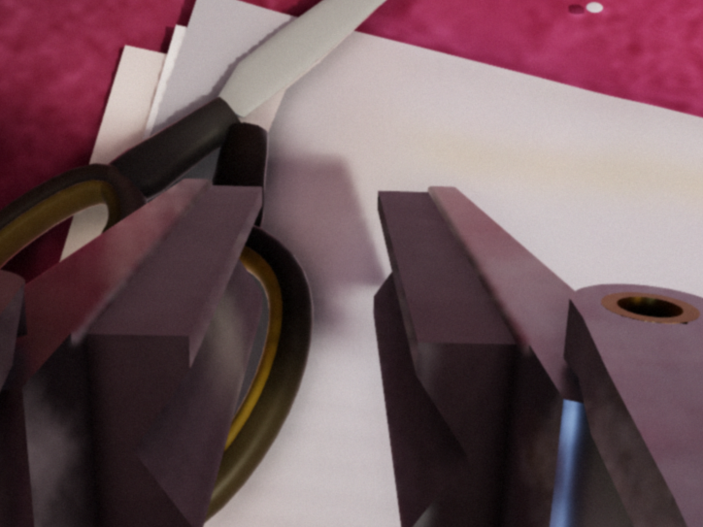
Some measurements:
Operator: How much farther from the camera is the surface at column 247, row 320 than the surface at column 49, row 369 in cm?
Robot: 5.6
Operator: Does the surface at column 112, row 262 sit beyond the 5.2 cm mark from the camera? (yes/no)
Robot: Yes
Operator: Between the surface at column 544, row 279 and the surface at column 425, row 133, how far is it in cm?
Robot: 8.6
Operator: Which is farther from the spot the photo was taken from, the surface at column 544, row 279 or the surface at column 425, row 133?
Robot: surface at column 425, row 133
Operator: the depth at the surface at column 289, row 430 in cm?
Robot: 13.1
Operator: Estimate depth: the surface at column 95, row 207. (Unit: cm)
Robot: 15.0
